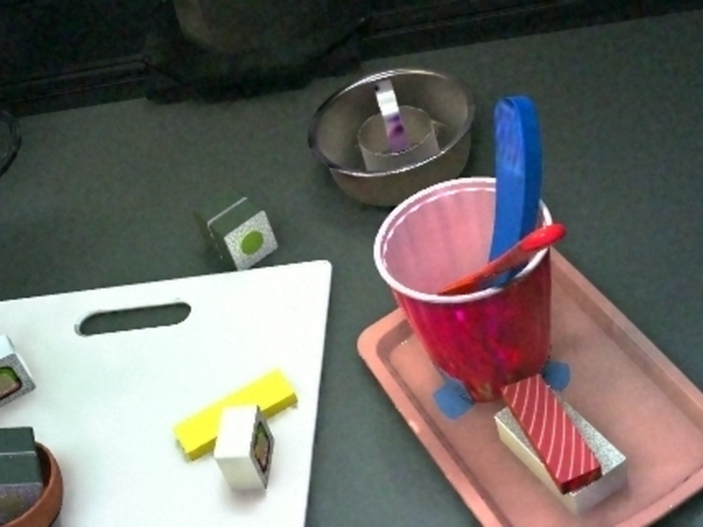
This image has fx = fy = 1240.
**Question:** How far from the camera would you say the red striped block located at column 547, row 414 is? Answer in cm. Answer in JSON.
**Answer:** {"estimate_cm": 67.8}

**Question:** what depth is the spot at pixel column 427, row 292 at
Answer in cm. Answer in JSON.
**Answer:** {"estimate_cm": 74.2}

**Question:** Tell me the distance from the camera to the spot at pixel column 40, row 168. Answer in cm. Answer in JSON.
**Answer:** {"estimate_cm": 102.7}

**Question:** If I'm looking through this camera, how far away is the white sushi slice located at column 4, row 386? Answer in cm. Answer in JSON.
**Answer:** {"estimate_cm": 81.8}

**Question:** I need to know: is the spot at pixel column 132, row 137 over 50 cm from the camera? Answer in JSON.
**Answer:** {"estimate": true}

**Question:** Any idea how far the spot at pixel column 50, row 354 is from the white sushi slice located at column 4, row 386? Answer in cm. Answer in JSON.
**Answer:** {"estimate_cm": 4.4}

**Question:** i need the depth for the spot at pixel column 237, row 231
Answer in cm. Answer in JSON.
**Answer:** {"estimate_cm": 85.4}

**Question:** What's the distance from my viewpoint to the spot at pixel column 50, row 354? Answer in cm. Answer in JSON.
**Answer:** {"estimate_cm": 85.2}

